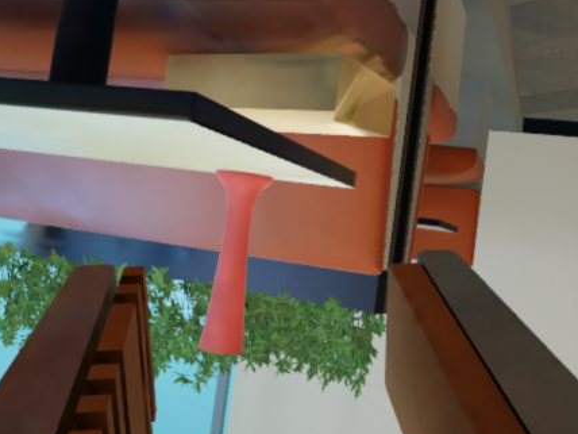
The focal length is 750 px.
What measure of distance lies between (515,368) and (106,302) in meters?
0.035

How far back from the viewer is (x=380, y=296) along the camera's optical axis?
184.4cm

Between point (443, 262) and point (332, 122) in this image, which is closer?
point (443, 262)

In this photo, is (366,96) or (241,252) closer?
(241,252)

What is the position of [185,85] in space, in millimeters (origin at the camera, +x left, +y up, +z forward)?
(206, 262, 1477)

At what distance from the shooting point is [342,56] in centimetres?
130.5

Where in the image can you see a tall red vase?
[231, 319]

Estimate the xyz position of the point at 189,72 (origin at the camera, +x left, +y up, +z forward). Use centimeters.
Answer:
(19.8, 28.9, 147.5)

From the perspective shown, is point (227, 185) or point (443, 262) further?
point (227, 185)

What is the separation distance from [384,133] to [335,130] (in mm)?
99

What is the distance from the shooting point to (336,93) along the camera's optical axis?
1303mm

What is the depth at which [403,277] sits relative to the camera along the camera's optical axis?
7.0cm

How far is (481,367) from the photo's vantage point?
5.5cm

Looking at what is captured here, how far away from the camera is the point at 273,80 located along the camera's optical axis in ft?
4.504

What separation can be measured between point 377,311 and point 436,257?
5.895ft

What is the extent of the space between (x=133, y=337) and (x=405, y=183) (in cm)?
197.3

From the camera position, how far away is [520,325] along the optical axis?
6.0cm

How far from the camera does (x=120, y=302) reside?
66 millimetres
